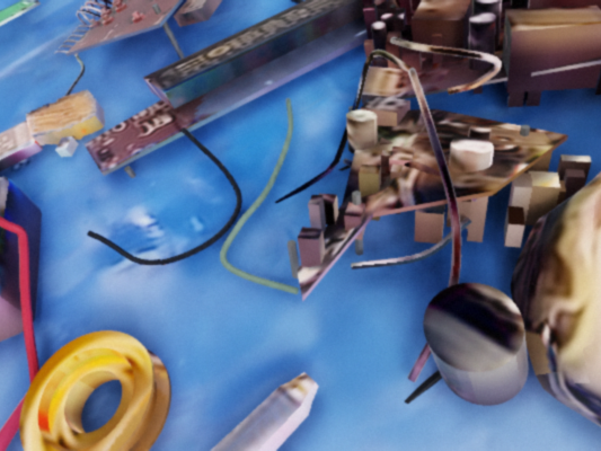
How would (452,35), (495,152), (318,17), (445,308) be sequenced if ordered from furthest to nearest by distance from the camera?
(318,17), (452,35), (495,152), (445,308)

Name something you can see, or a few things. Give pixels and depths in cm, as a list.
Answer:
- yellow tape roll [132,367]: 16.1 cm
- pale elongated bar [281,422]: 14.2 cm
- brown circuit board [377,176]: 16.7 cm
- grey cylinder [465,314]: 13.3 cm
- long display board [303,45]: 25.0 cm

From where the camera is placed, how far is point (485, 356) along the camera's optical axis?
0.414 feet

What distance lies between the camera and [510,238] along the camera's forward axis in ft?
0.495

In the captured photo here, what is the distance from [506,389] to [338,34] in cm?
18.0

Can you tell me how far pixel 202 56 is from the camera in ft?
0.790

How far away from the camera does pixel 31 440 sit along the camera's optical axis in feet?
0.511

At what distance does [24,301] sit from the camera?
0.186 metres

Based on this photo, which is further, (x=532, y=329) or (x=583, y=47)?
(x=583, y=47)

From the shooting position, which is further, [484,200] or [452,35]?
[452,35]

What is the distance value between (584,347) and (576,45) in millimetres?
104

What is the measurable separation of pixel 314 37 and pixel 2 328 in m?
0.177

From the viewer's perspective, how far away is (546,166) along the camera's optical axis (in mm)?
165

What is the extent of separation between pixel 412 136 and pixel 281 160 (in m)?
0.054

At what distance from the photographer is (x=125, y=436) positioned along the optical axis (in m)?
0.149

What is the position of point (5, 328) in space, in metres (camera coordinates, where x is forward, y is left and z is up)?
(0.190, 0.106, -0.037)

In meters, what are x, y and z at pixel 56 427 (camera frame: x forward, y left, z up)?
(0.160, 0.074, -0.062)

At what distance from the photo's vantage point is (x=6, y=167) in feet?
0.837
